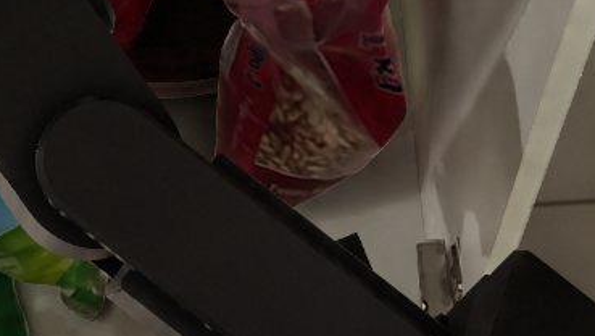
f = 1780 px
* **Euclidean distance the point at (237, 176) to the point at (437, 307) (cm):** 38.5
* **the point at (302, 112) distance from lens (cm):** 100.4
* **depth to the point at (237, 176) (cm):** 59.6
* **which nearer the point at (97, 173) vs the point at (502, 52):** point at (97, 173)
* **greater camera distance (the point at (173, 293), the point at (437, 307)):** point at (437, 307)
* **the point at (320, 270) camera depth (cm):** 58.8
